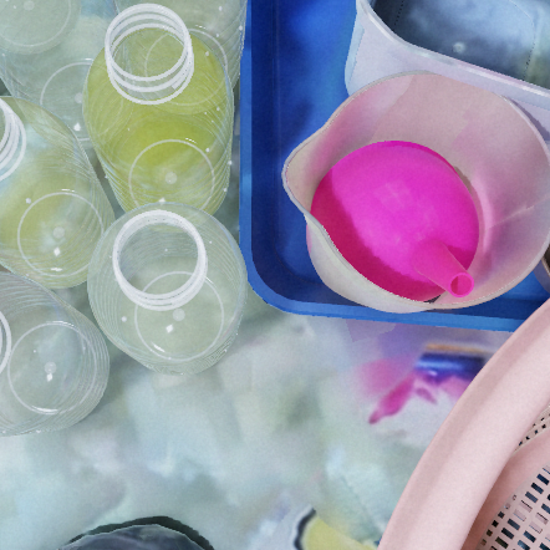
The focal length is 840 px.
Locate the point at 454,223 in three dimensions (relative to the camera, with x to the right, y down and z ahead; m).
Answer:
(0.079, -0.024, 0.388)

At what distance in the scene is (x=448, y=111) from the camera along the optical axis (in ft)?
1.28

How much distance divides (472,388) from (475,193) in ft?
0.65

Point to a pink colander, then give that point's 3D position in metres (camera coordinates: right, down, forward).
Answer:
(427,518), at (0.038, 0.061, 0.228)

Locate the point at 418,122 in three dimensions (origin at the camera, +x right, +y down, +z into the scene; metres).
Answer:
(0.067, -0.074, 0.407)

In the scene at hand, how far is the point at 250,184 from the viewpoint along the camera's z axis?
42.3 cm

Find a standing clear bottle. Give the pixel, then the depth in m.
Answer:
(174, 288), 0.443 m

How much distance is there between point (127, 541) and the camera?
1.305 feet

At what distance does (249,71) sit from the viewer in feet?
1.42

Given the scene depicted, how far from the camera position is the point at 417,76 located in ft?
1.19

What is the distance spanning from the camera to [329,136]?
36.8cm

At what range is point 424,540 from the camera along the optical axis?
0.740 feet

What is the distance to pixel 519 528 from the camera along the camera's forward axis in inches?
16.90
